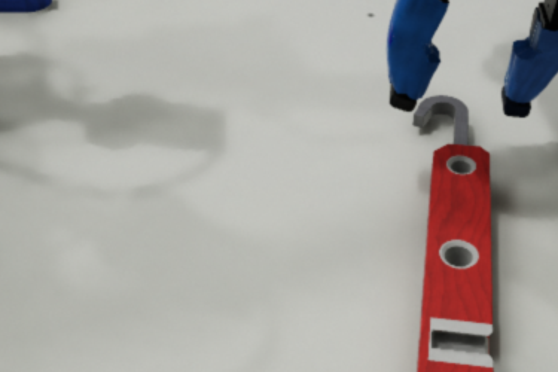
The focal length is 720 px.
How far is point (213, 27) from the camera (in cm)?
41.6
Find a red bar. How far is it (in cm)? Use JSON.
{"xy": [462, 232], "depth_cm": 27.5}
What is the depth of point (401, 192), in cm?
31.3
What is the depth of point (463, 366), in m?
0.232
